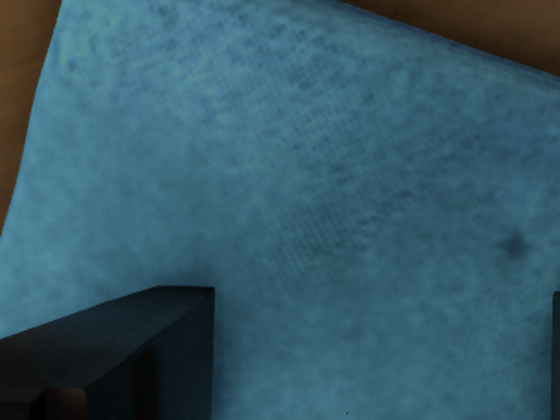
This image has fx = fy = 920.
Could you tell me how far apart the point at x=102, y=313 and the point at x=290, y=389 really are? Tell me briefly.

My estimate is 3.1 cm.

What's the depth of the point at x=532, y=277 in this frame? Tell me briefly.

Estimated at 12.7 cm.

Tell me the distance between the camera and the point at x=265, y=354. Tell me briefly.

That's 13.5 cm.

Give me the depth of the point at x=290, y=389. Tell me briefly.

Roughly 13.6 cm from the viewpoint.

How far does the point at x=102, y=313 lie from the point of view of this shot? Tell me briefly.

About 12.2 cm from the camera.

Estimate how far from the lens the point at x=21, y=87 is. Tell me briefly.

About 13.9 cm.

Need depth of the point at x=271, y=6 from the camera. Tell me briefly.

That's 12.0 cm.

